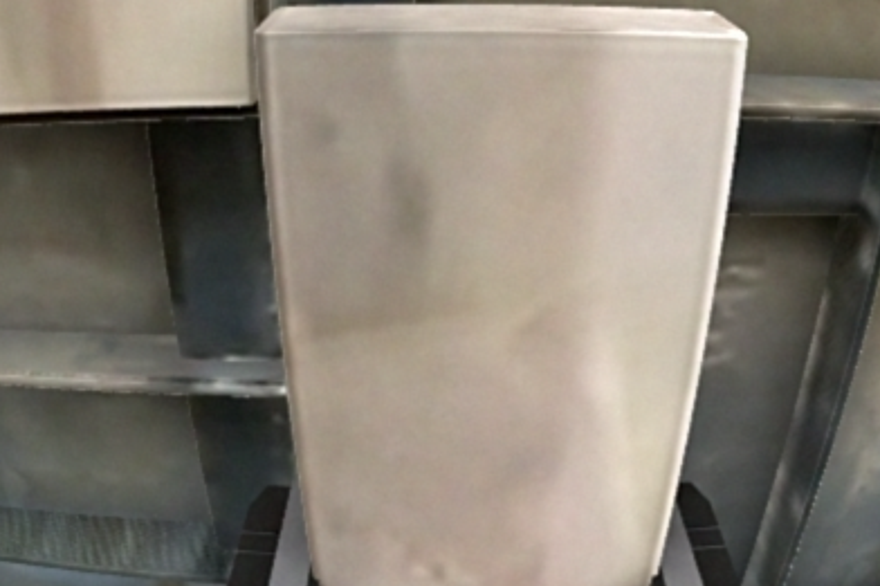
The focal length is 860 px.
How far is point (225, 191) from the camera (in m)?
0.13
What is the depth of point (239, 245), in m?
0.14
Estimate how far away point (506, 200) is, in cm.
8.4
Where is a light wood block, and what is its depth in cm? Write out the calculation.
Location: (459, 378)
Endpoints: (289, 413), (691, 413)
Apparent size = 691 - 289 = 402 px
Real size ≈ 4.6 cm
Distance from the camera = focal length * real size / apparent size = 860 * 4.6 / 402 = 9.8 cm
